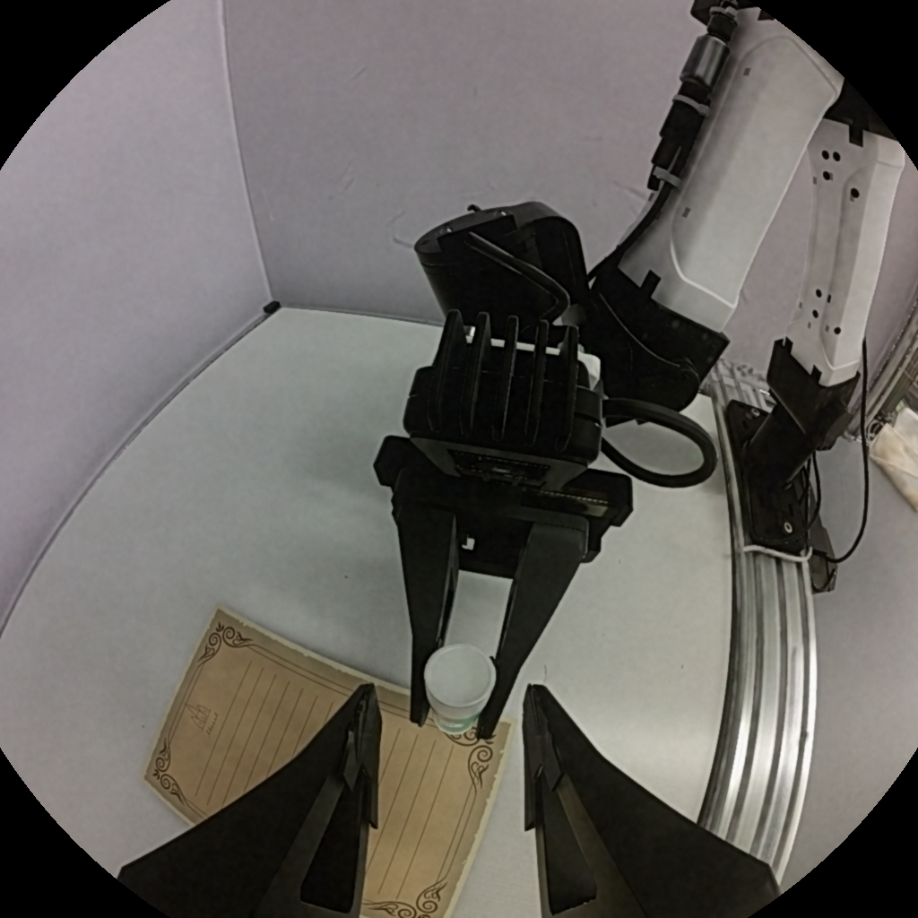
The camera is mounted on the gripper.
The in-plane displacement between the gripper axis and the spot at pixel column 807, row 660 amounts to 12 inches right and 5 inches down.
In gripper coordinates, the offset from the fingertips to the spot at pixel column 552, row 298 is 2 inches right, 4 inches up and 4 inches forward.
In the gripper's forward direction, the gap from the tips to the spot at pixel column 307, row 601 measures 6 inches.
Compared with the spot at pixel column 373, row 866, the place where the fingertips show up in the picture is higher.
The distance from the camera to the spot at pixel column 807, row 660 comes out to 7 inches.
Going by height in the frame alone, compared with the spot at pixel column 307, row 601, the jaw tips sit lower.
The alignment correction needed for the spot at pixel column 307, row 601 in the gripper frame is 4 inches left and 4 inches down.
